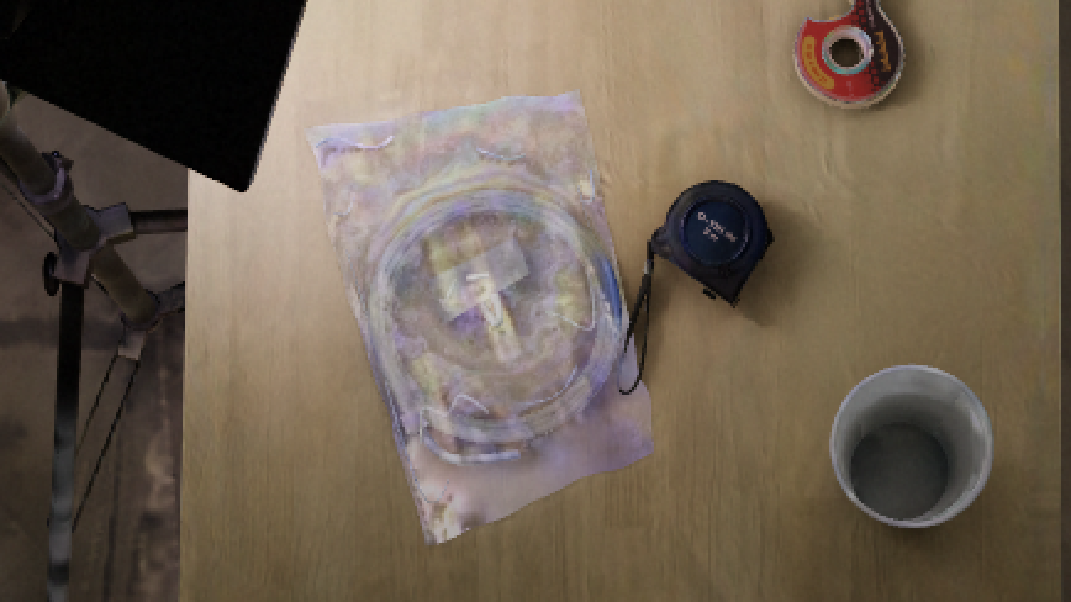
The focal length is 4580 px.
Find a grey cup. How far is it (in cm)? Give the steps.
Pixel: (879, 437)
Edge pixels: (854, 387), (969, 503)
Apparent size = √((969 - 854)² + (503 - 387)²) = 163 px
Actual size ≈ 9.0 cm
Depth = focal length · actual size / apparent size = 4580 · 9.0 / 163 = 252.9 cm
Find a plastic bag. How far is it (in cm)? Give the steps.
Pixel: (497, 183)
Edge pixels: (441, 108), (534, 500)
Apparent size = √((534 - 441)² + (500 - 108)²) = 403 px
Actual size ≈ 23.9 cm
Depth = focal length · actual size / apparent size = 4580 · 23.9 / 403 = 271.6 cm
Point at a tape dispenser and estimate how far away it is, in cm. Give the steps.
Pixel: (867, 8)
Edge pixels: (804, 20), (905, 53)
Apparent size = √((905 - 804)² + (53 - 20)²) = 106 px
Actual size ≈ 6.2 cm
Depth = focal length · actual size / apparent size = 4580 · 6.2 / 106 = 267.9 cm
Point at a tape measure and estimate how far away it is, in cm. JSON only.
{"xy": [709, 240], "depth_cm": 265.9}
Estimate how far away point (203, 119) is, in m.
2.373
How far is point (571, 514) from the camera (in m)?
2.670
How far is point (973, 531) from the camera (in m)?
2.659
